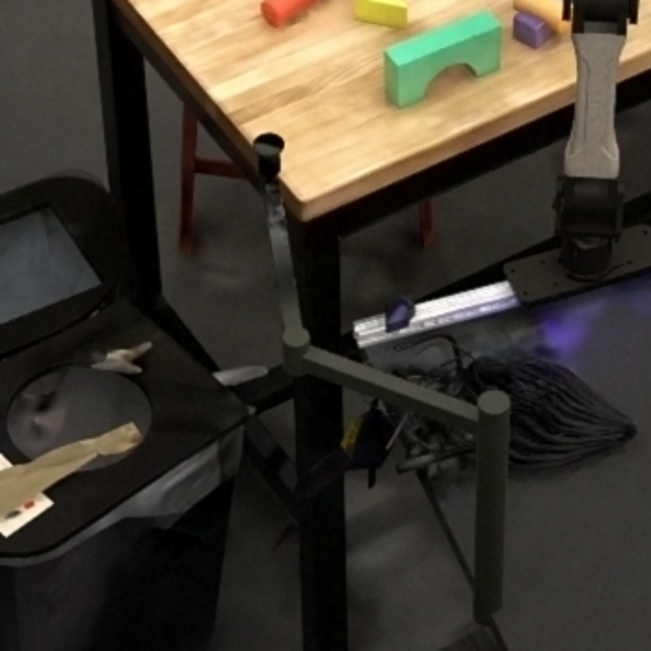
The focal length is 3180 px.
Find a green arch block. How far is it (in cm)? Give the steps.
Position in the image: (480, 30)
Edge pixels: (385, 82), (501, 35)
Size in pixels = √((501 - 385)² + (82 - 35)²) = 125 px
Actual size ≈ 16.1 cm
Distance from the camera = focal length · actual size / size in pixels = 3180 · 16.1 / 125 = 409.6 cm
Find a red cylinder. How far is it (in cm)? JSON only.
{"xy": [281, 12], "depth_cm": 411.8}
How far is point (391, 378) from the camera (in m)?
3.425
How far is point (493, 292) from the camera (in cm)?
391.9
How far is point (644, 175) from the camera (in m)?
5.388
